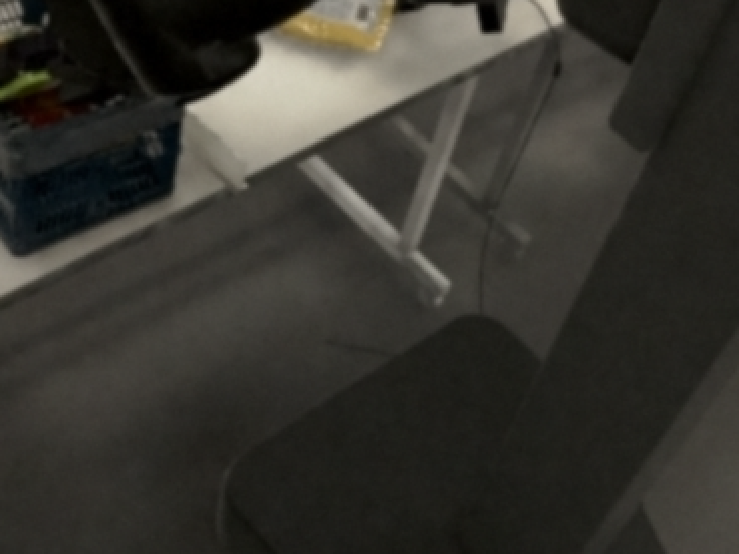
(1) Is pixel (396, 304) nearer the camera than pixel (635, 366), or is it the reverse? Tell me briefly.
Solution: Closer: pixel (635, 366)
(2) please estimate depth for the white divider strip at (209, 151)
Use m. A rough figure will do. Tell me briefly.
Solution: 1.4 m, roughly.
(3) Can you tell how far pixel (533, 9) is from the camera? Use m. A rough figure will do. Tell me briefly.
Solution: Close to 1.7 m.
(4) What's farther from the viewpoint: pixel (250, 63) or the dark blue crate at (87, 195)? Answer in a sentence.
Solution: The dark blue crate at (87, 195) is deeper.
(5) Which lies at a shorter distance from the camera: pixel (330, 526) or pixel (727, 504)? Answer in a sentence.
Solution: Pixel (330, 526) is in front.
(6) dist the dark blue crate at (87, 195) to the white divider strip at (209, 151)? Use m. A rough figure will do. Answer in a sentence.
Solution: I get 0.2 m.
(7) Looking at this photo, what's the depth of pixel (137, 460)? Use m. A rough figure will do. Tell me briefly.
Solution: Maybe 2.0 m.
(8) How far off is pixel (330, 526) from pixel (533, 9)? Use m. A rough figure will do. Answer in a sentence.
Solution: I'd say 0.8 m.
